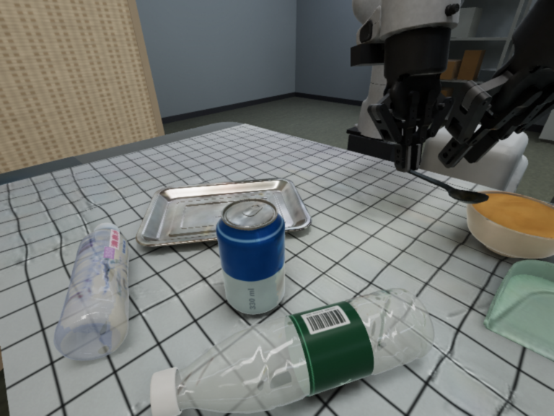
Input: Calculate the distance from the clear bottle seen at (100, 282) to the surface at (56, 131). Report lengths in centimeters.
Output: 93.2
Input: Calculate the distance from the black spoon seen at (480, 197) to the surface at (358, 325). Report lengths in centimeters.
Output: 23.2
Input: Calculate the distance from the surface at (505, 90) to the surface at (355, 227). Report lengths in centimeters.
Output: 24.9
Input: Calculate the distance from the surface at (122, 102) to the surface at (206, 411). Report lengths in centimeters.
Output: 114.3
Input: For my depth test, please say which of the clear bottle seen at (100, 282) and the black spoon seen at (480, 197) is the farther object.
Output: black spoon
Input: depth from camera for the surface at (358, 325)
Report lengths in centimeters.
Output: 22.3
